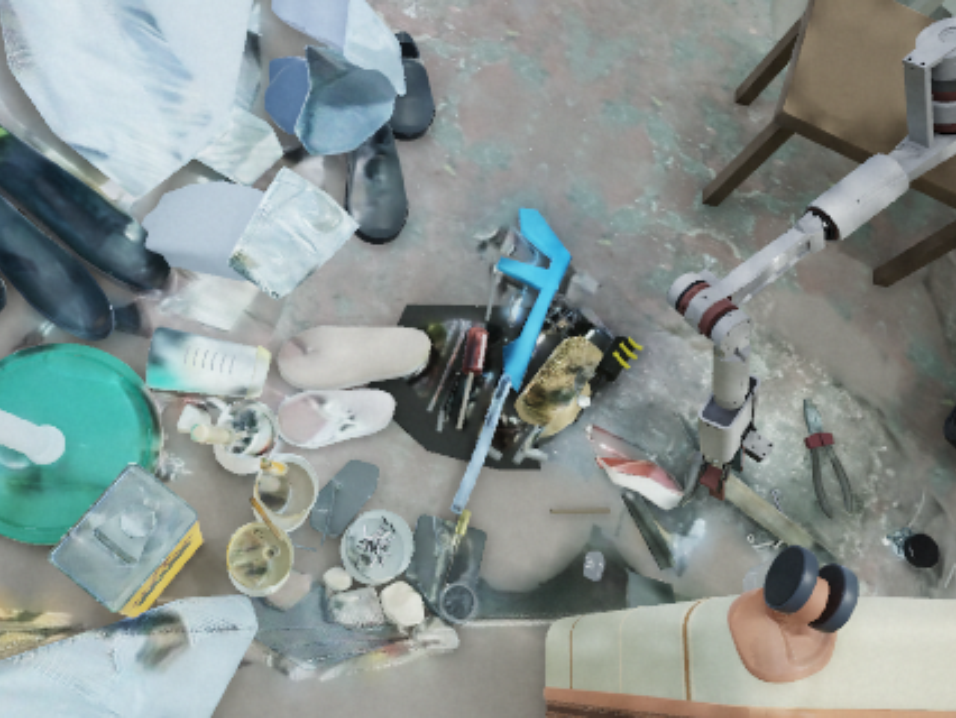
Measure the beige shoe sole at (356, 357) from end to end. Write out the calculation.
Physical size ~ 19.5 cm
Edge pixels: (278, 357), (425, 357)
Apparent size = 425 - 278 = 147 px
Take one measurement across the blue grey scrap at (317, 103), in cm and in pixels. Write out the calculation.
Physical size ~ 13.6 cm
Edge pixels: (291, 134), (352, 63)
Apparent size = sqrt((352 - 291)**2 + (134 - 63)**2) = 94 px
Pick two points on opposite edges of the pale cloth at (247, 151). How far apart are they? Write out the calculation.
Physical size ~ 7.6 cm
Edge pixels: (223, 134), (269, 168)
Apparent size = sqrt((269 - 223)**2 + (168 - 134)**2) = 57 px
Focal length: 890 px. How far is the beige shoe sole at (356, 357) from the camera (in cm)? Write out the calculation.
Distance = focal length * physical size / apparent size = 890 * 19.5 / 147 = 118.1 cm
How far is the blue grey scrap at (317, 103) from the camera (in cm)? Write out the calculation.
Distance = focal length * physical size / apparent size = 890 * 13.6 / 94 = 128.8 cm
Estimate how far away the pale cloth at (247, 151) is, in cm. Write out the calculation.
Distance = focal length * physical size / apparent size = 890 * 7.6 / 57 = 118.7 cm
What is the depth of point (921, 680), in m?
0.667
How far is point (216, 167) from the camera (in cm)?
121.2
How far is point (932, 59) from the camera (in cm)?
90.1
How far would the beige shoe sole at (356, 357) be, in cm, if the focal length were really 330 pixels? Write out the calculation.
Distance = focal length * physical size / apparent size = 330 * 19.5 / 147 = 43.8 cm
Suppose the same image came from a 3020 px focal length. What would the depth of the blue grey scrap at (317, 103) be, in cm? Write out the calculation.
Distance = focal length * physical size / apparent size = 3020 * 13.6 / 94 = 436.9 cm
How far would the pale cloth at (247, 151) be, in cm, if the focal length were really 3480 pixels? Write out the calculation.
Distance = focal length * physical size / apparent size = 3480 * 7.6 / 57 = 464.0 cm
